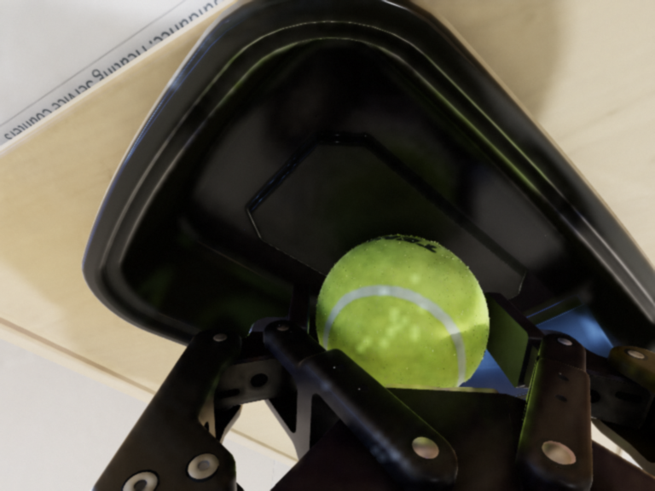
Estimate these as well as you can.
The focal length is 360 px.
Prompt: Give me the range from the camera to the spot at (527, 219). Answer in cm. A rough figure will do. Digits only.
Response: 15

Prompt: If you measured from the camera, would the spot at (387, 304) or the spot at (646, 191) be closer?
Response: spot at (387, 304)

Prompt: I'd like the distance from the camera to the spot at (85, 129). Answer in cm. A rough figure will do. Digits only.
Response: 13

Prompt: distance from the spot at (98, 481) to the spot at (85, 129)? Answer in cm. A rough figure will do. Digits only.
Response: 12

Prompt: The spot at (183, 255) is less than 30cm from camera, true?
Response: Yes

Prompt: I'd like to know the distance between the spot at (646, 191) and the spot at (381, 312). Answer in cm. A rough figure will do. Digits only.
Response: 12

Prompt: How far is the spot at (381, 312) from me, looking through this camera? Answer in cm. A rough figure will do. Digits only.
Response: 12

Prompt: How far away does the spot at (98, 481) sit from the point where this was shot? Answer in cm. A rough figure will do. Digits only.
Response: 6

